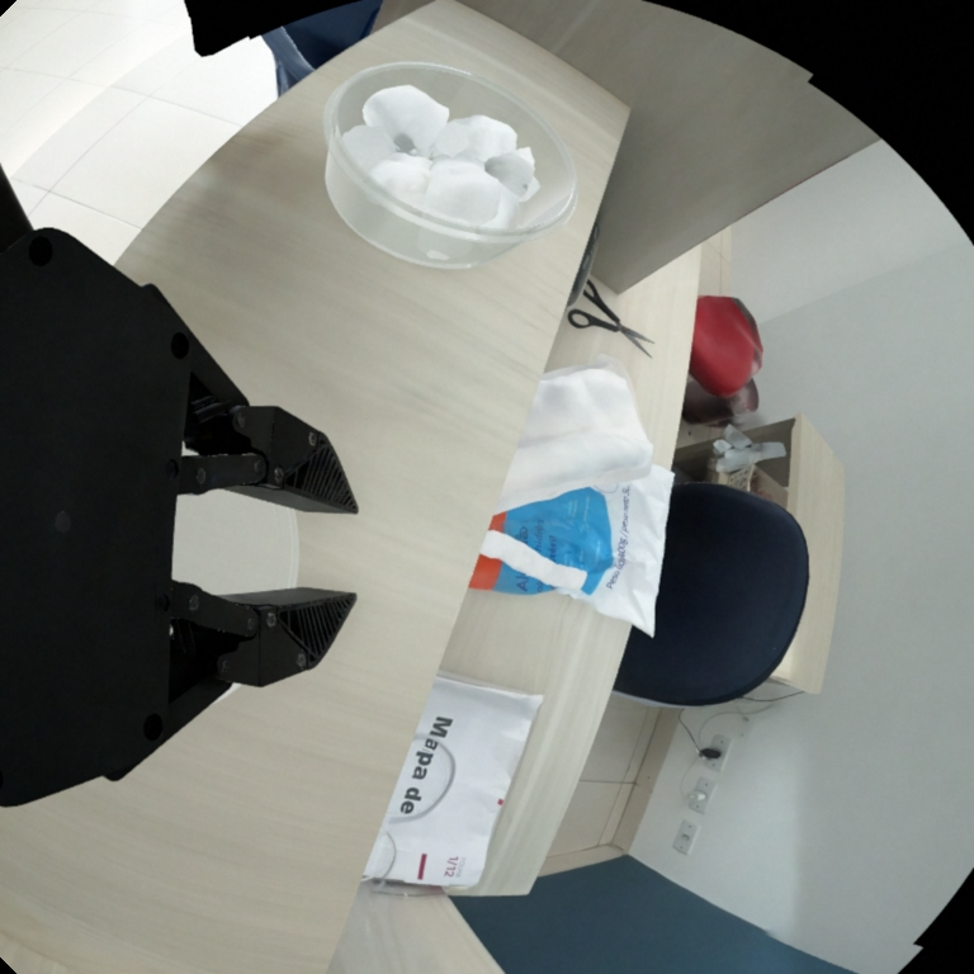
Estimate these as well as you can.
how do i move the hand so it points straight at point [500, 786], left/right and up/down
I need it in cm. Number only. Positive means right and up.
(4.9, -26.5)
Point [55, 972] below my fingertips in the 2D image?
yes
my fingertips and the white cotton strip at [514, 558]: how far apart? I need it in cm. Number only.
31.7
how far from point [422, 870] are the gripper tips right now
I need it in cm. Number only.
43.8
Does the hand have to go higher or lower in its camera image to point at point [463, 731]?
down
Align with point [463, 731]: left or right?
right
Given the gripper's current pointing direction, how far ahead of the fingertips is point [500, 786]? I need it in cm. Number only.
31.2
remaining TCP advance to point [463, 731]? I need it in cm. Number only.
27.9
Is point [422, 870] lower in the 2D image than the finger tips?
yes
